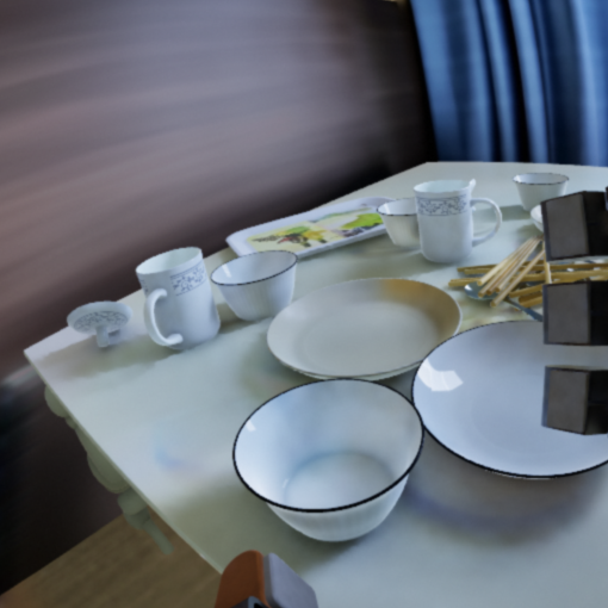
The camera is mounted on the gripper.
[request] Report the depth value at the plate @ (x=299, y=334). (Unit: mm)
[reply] 469
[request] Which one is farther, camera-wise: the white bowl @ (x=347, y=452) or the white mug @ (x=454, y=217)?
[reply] white mug
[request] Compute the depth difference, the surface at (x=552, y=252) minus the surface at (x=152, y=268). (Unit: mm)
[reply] -341
